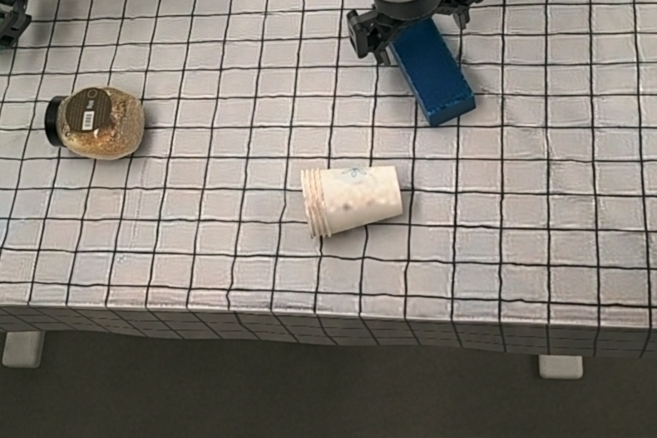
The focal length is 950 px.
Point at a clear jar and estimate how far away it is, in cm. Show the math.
Position in the image: (79, 116)
Edges: (56, 122), (143, 122)
Size in the image = 143 - 56 = 87 px
True size ≈ 9.8 cm
Depth = focal length * true size / size in the image = 950 * 9.8 / 87 = 107.0 cm
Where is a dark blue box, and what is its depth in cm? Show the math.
Position in the image: (424, 47)
Edges: (408, 85), (455, 60)
Size in the image = sqrt((455 - 408)^2 + (85 - 60)^2) = 53 px
True size ≈ 6.1 cm
Depth = focal length * true size / size in the image = 950 * 6.1 / 53 = 109.3 cm
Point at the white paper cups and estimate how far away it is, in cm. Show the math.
Position in the image: (338, 192)
Edges: (322, 202), (399, 189)
Size in the image = sqrt((399 - 322)^2 + (202 - 189)^2) = 78 px
True size ≈ 8.0 cm
Depth = focal length * true size / size in the image = 950 * 8.0 / 78 = 97.4 cm
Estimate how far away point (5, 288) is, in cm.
108.0
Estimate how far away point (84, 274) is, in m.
1.065
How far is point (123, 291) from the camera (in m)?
1.046
